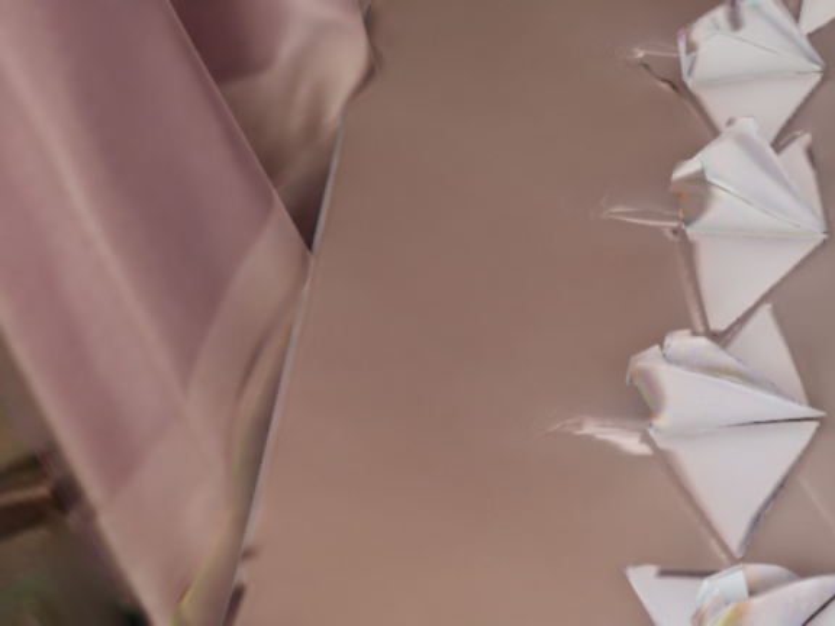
true width of the paper bird @ [748, 207] = 58 millimeters
the paper bird @ [748, 207] distance from lens = 895 millimeters
